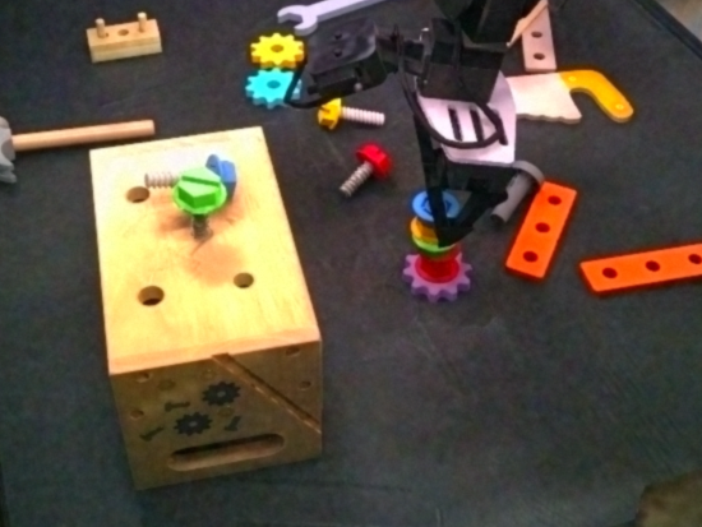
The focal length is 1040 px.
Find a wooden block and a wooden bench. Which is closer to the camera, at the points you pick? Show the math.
Wooden block: at (102, 49), depth ≈ 104.4 cm
Wooden bench: at (190, 396), depth ≈ 63.2 cm
Compare the depths: 63.2 < 104.4
Answer: wooden bench
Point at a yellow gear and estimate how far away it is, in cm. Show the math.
Location: (263, 55)
Edges: (251, 52), (303, 52)
Size in the image = 303 − 251 = 52 px
Real size ≈ 5.2 cm
Depth = focal length × real size / size in the image = 1040 × 5.2 / 52 = 104.0 cm
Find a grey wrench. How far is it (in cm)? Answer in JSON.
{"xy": [345, 0], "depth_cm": 111.1}
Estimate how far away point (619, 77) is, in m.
1.016
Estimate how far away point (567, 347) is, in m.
0.772
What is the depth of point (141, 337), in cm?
62.5
